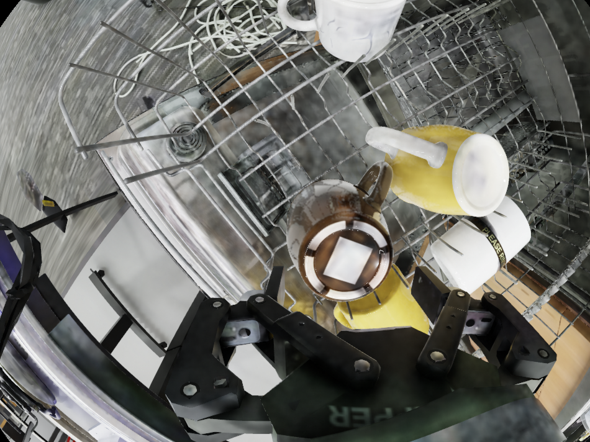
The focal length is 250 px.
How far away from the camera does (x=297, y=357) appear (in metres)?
0.09

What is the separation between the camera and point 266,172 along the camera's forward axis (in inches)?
14.76

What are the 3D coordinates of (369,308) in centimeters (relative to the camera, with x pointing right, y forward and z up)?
(7.3, 22.9, -8.6)

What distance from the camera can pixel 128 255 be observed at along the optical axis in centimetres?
97.7

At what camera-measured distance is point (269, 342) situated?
0.11 metres

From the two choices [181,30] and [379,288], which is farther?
[379,288]

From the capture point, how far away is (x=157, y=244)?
958 mm

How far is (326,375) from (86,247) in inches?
55.51

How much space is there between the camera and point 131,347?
117.8 centimetres

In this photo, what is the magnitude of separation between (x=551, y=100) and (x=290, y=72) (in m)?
0.45

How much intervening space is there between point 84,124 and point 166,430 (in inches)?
47.66

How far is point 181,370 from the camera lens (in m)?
0.06

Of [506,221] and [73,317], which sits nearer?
[73,317]

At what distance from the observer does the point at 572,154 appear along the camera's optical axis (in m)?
0.38

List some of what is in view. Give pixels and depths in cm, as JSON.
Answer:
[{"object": "yellow mug", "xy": [438, 174], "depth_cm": 16.2}, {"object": "dishwasher rack", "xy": [541, 90], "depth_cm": 20.4}, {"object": "brown mug", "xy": [349, 231], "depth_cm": 17.0}]

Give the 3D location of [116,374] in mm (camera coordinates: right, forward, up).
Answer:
(-177, 167, -148)

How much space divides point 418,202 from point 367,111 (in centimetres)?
43.8

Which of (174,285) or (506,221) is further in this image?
(174,285)
